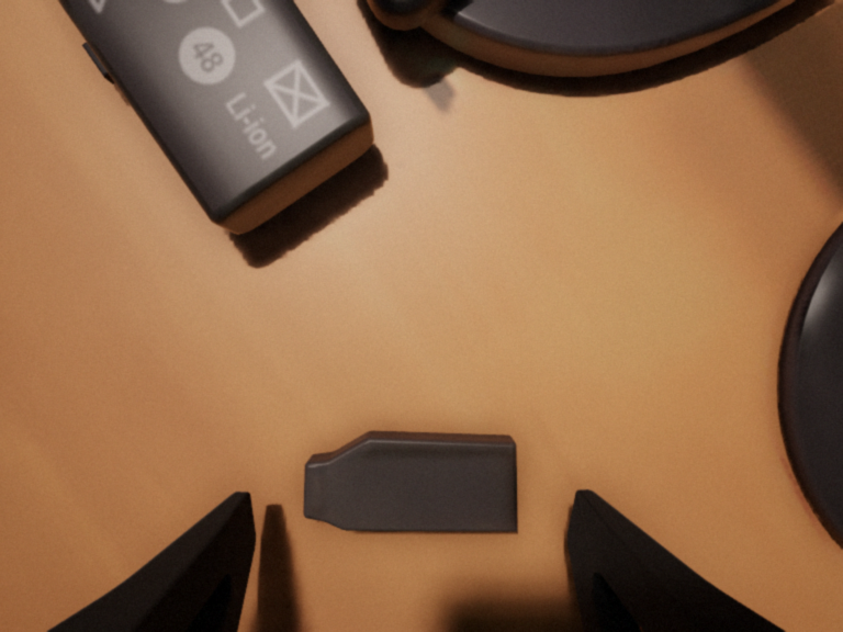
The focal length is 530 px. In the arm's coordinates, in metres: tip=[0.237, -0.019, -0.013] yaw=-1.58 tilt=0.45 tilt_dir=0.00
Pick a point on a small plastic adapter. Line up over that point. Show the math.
Small plastic adapter: at (462, 487)
Going straight down, the gripper lands at: (411, 502)
Offset right in the image ~ 0.011 m
Offset up in the image ~ 0.003 m
Image right, in the arm's axes = (cos(yaw), sin(yaw)) = (cos(-1.58), sin(-1.58)) = (-0.009, -1.000)
Image up, in the arm's axes = (-sin(yaw), cos(yaw)) = (1.000, -0.009)
Move = offset right * image right + offset up * image up = 0.011 * (-0.009, -1.000) + 0.003 * (1.000, -0.009) = (0.003, -0.011) m
New position = tip + move = (0.237, -0.019) + (0.003, -0.011) = (0.240, -0.030) m
Distance to move = sqrt(0.003**2 + (-0.011)**2) = 0.011 m
Lined up already (within 0.02 m)? 0.011 < 0.02, so yes
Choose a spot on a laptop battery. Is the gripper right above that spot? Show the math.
Laptop battery: at (282, 105)
Going straight down, the gripper lands at: (411, 502)
Offset right in the image ~ -0.027 m
Offset up in the image ~ 0.080 m
Image right, in the arm's axes = (cos(yaw), sin(yaw)) = (cos(-1.58), sin(-1.58)) = (-0.009, -1.000)
Image up, in the arm's axes = (-sin(yaw), cos(yaw)) = (1.000, -0.009)
Move = offset right * image right + offset up * image up = -0.027 * (-0.009, -1.000) + 0.080 * (1.000, -0.009) = (0.080, 0.026) m
New position = tip + move = (0.237, -0.019) + (0.080, 0.026) = (0.317, 0.007) m
Distance to move = sqrt(0.080**2 + 0.026**2) = 0.084 m
Lined up (within 0.02 m)? 0.084 >= 0.02, so no
